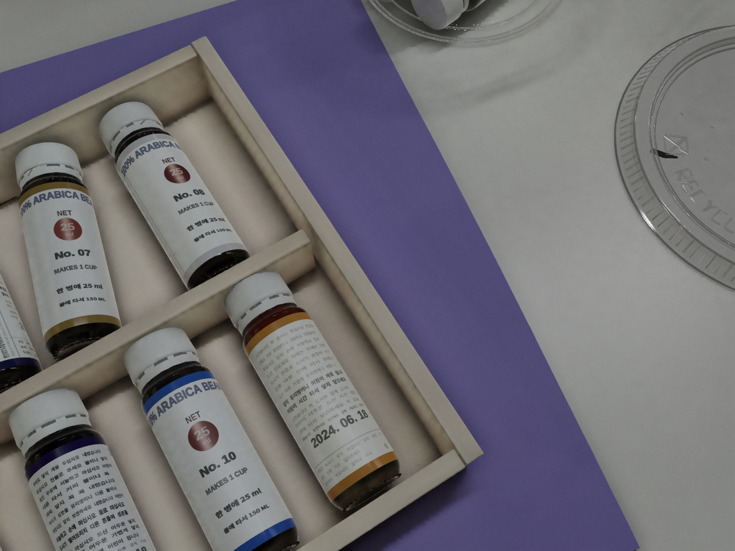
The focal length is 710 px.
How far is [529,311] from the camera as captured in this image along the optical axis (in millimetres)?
250

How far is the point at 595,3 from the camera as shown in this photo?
11.96 inches

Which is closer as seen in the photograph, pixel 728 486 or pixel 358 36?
pixel 728 486

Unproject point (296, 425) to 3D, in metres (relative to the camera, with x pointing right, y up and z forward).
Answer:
(-0.022, -0.045, 0.214)

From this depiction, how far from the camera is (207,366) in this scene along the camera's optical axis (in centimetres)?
24.2

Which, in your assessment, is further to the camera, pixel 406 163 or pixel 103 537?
pixel 406 163

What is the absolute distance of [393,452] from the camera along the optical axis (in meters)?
0.213

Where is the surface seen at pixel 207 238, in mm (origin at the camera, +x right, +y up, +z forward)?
(-53, 12, 234)

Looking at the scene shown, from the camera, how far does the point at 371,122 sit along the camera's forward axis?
281 millimetres

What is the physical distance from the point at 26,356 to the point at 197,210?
0.235ft

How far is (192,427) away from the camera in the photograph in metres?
0.209

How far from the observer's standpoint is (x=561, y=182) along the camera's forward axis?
0.887 feet

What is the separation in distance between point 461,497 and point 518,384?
0.042m

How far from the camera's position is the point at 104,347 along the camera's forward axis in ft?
0.723

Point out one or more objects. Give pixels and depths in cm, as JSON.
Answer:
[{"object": "white-labeled bottle", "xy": [82, 301], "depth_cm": 22.7}]

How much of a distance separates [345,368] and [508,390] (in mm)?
55

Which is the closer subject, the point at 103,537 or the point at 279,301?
the point at 103,537

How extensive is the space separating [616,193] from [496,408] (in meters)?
0.097
